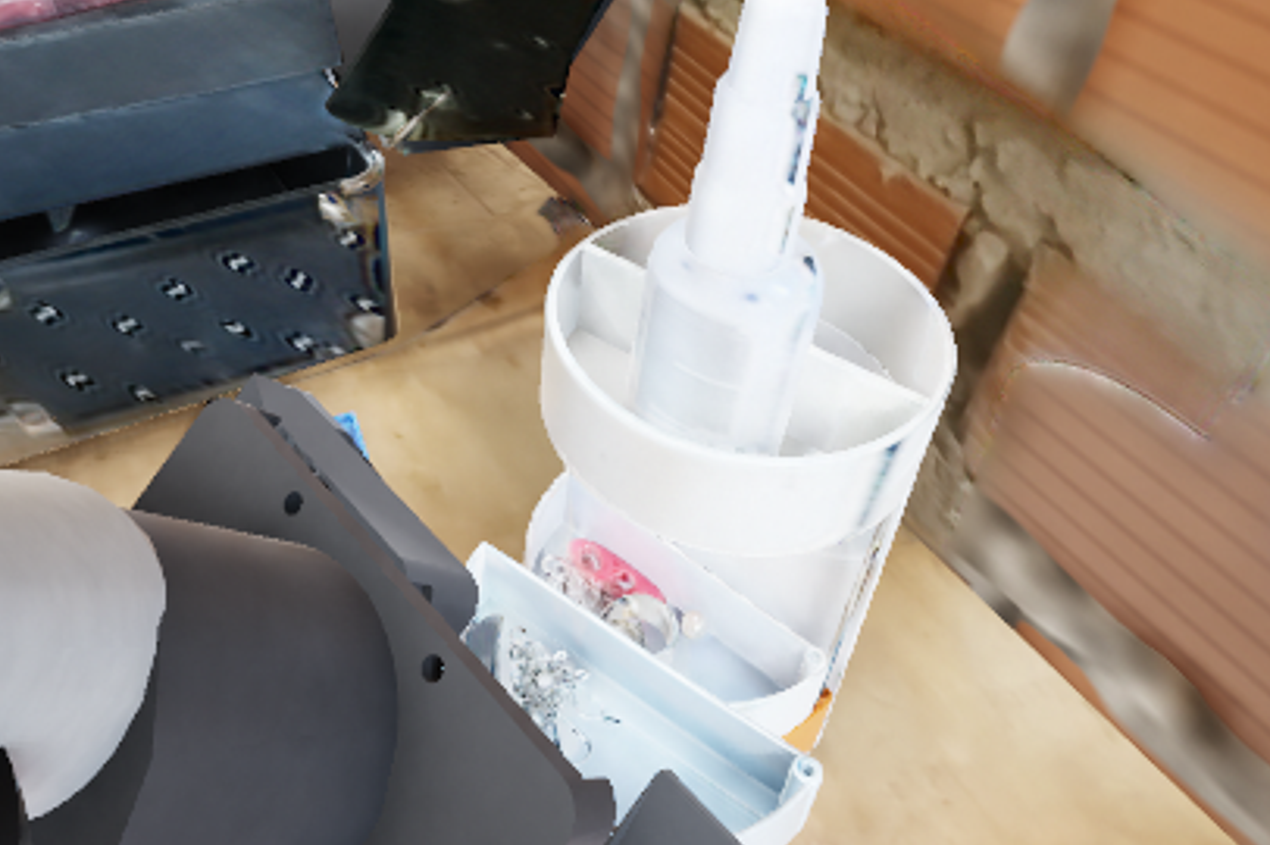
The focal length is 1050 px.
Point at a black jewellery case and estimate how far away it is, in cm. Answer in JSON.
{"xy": [60, 226], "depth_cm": 52.2}
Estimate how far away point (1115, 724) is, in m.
0.356
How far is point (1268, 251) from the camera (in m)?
0.271
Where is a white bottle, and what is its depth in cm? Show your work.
Pixel: (742, 308)
Endpoints: (653, 248), (822, 279)
Span in pixels = √((822 - 653)² + (279 - 248)²) = 172 px
Physical span ≈ 3.6 cm
Depth = focal length × physical span / span in pixels = 1050 × 3.6 / 172 = 22.0 cm
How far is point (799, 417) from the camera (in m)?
0.267
